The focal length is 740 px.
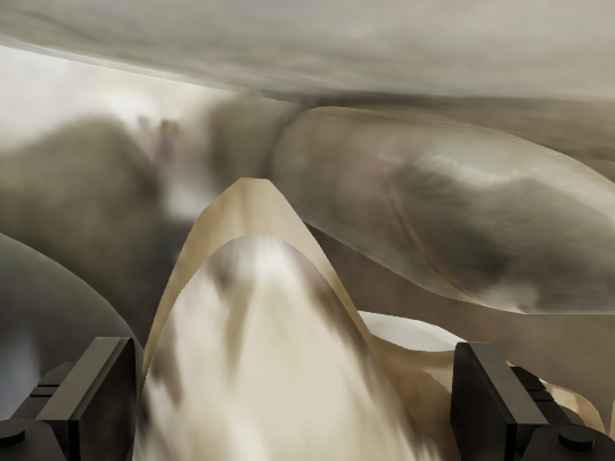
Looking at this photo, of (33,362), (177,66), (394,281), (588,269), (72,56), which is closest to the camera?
(588,269)

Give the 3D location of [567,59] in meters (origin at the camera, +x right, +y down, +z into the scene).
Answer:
(0.042, -0.027, 0.118)

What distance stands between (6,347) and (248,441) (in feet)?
0.317

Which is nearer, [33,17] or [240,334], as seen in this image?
[240,334]

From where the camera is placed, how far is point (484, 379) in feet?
0.426

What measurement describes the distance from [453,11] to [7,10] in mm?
125

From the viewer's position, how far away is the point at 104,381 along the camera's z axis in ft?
0.419

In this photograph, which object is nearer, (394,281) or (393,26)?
(393,26)

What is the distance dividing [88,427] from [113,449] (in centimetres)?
1.8

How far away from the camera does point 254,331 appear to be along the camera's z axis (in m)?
0.151

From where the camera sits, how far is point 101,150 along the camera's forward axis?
29.6 centimetres

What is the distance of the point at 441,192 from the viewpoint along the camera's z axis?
183mm

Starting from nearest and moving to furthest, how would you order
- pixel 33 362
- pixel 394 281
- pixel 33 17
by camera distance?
1. pixel 33 17
2. pixel 33 362
3. pixel 394 281

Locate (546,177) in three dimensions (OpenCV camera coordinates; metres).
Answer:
(0.052, -0.012, 0.162)

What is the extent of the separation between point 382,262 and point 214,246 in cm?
7.5

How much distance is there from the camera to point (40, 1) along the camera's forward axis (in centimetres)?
15.2

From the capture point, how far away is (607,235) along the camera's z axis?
142 mm

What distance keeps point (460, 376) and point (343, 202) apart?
3.77 inches

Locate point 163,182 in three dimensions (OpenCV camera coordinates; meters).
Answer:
(-0.058, -0.019, 0.300)

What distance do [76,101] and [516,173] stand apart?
0.190m

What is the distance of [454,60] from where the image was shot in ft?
0.446

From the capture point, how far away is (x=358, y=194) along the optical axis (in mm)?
222

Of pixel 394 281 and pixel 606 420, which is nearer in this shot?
pixel 606 420
